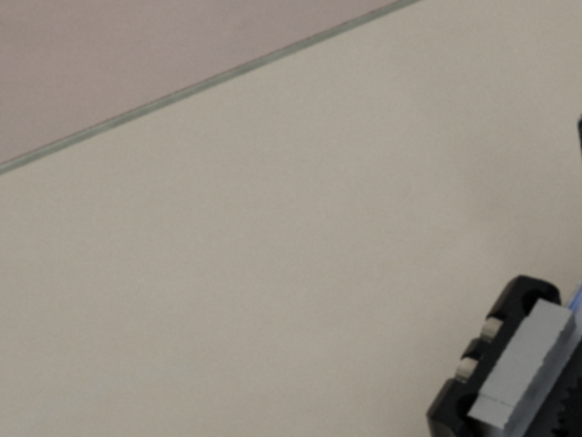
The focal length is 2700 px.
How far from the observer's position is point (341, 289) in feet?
2.003

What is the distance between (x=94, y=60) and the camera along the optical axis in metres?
0.665

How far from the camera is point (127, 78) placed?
25.96 inches

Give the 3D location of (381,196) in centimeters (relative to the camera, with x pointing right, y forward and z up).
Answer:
(2.1, 62.5, 0.5)

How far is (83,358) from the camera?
0.611 m

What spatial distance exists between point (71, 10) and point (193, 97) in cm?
4.5

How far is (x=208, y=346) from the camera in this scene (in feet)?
1.992

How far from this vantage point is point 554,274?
1.979 ft

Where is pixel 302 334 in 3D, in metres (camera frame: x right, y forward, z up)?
(0.002, 0.605, -0.026)

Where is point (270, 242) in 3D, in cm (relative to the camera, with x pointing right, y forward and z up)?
(-0.5, 62.2, -0.5)

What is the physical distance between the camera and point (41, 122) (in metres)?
0.655

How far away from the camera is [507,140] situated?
629 millimetres

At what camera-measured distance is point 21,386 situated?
60.9cm

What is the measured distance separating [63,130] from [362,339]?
0.100 meters
